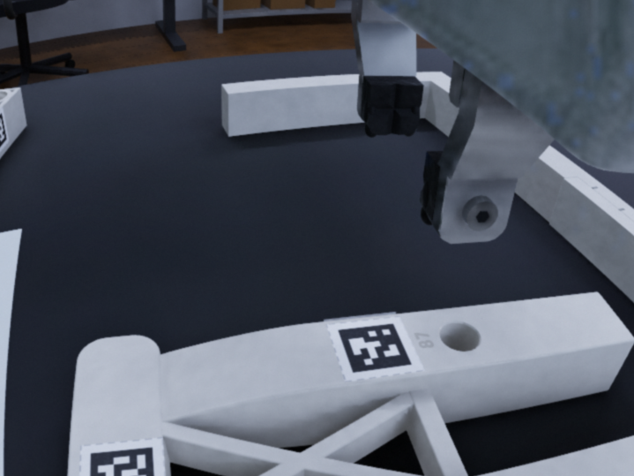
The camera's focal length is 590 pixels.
In camera coordinates, the spot at (327, 250) has a depth of 29 cm.
Straight-line distance, the spot at (543, 132) to the spot at (137, 88): 42 cm.
The additional distance from the camera to the spot at (623, 263), beyond the spot at (543, 132), is 16 cm.
The spot at (137, 88) appears at a camera distance of 47 cm.
The 3D distance between the spot at (426, 149) and the spot at (506, 379) comes to 23 cm.
